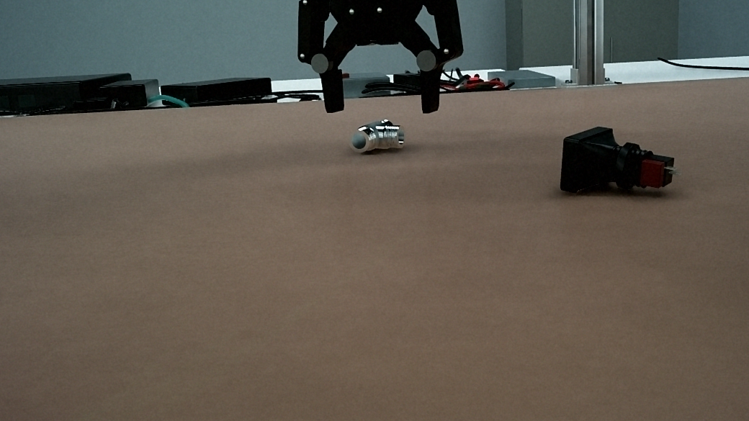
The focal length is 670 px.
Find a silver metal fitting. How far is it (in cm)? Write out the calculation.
Location: (374, 134)
Endpoints: (348, 139), (405, 132)
Size in pixels = sqrt((405 - 348)^2 + (139 - 132)^2) = 57 px
Real size: about 5.2 cm
Distance from the camera = focal length * real size / size in pixels = 670 * 5.2 / 57 = 61.1 cm
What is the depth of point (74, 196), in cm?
47.9
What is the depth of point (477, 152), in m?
0.57
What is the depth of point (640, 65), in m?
1.63
